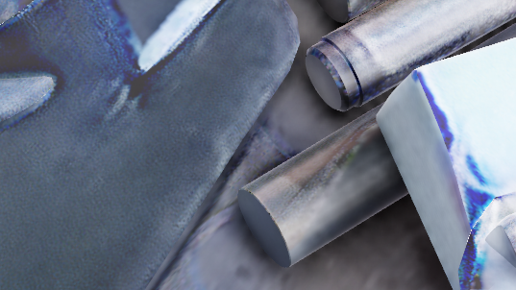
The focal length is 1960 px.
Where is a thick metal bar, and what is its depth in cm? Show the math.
Pixel: (286, 213)
Opposite edges: (307, 148), (354, 227)
Size in the image = sqrt((354 - 307)**2 + (227 - 148)**2) = 92 px
Physical size ~ 5.0 cm
Depth = focal length * physical size / size in the image = 1960 * 5.0 / 92 = 106.5 cm
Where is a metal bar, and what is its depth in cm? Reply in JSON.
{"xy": [354, 81], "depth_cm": 109.7}
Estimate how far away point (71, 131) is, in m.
1.099
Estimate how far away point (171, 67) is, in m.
1.111
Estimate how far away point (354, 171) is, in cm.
107.3
